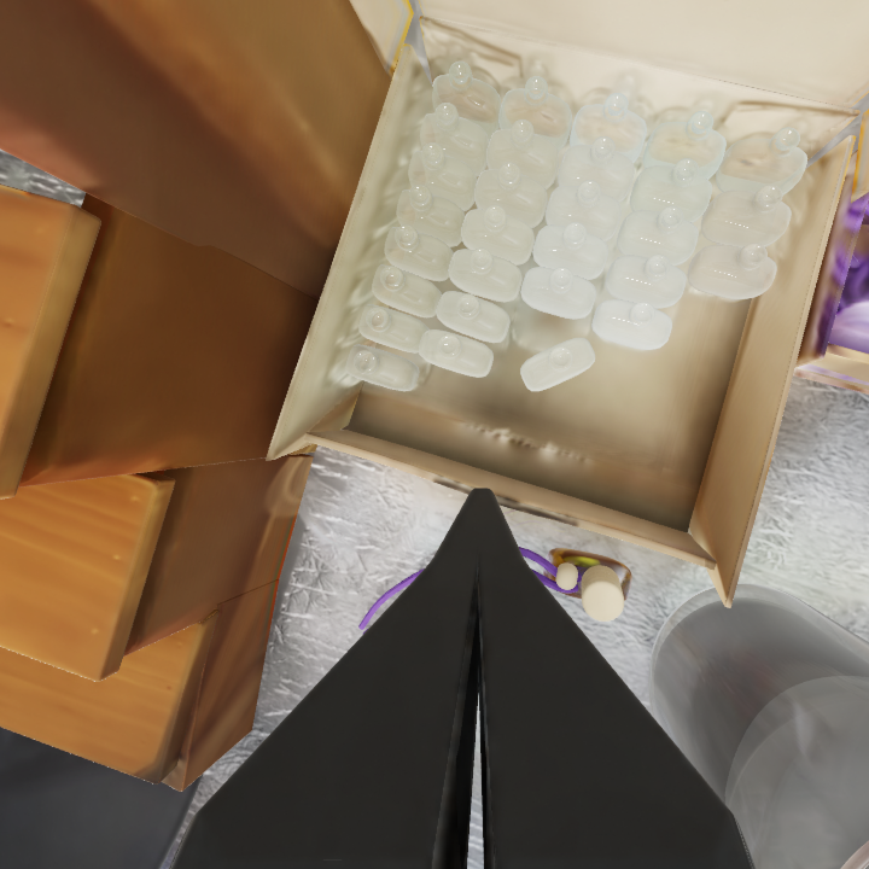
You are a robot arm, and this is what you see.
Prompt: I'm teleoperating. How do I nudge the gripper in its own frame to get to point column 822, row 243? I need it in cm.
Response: 14 cm to the right / 4 cm up / 11 cm forward

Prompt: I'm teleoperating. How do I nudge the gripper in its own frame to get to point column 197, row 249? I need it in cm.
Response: 9 cm to the left / 4 cm up / 7 cm forward

